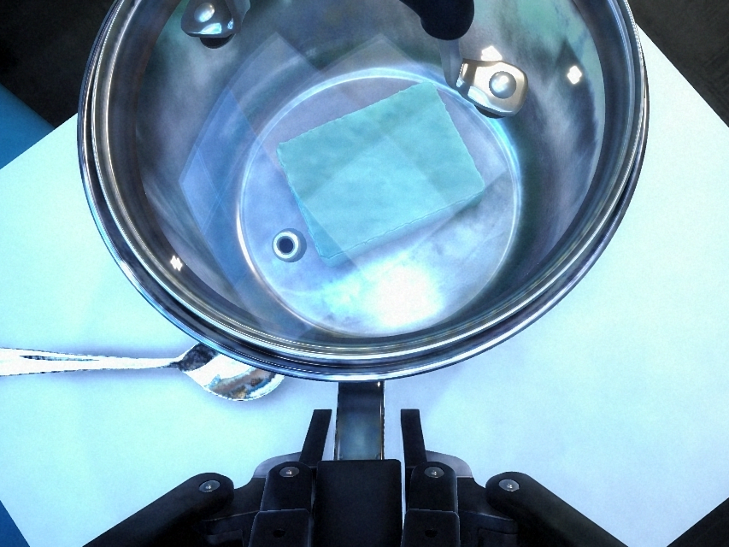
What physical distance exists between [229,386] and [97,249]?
10.0 centimetres

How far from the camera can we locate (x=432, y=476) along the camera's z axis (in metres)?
0.135

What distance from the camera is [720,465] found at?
0.252m

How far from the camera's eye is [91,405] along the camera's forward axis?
0.892 feet

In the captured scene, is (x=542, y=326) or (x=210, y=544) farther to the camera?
(x=542, y=326)

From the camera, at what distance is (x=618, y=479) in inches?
10.03

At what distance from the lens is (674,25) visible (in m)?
0.884

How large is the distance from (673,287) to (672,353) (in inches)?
1.31

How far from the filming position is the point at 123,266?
0.512 ft

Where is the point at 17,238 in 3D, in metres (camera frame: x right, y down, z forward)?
(-0.180, -0.018, 0.280)

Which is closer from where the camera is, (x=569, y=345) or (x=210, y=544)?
(x=210, y=544)

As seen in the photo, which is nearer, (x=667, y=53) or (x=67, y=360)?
(x=67, y=360)

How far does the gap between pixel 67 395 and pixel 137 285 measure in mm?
157

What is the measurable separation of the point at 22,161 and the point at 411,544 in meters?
0.283

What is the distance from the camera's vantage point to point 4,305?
278 millimetres

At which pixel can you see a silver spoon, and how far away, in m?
(204, 367), 0.268 m

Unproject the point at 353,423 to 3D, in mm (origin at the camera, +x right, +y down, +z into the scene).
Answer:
(-3, 43, 148)

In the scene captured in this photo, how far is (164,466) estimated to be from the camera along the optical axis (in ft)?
0.879
